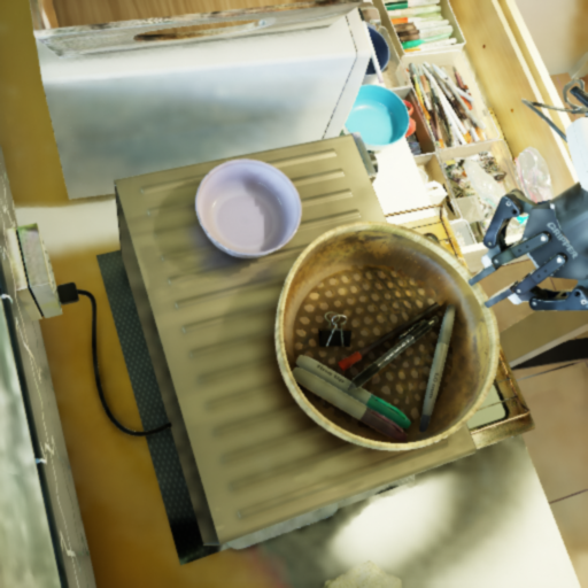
[request] How far back from the gel pen near (361,379) is the surface at (443,45) along the optical axis? A rough figure will do.
[reply] 77 centimetres.
[request] How far back from the pale purple bowl near (267,201) is the surface at (543,16) along the optical axis? A rough figure will do.
[reply] 134 centimetres.
[request] How far back from the surface at (303,229) is the surface at (516,134) along the optical axis? A rough figure will do.
[reply] 64 centimetres.
[request] Range to the green-capped marker near (333,381)? A rough figure will do.
[reply] 74 centimetres.
[request] In this picture, how far from the camera is the surface at (466,502)? A rough figure will do.
[reply] 102 centimetres.
[request] How far into the scene is the surface at (223,325), counting from the camera? A rough figure will do.
[reply] 77 centimetres.
[request] distance from camera to the surface at (376,459)? A rough figure will do.
[reply] 75 centimetres.
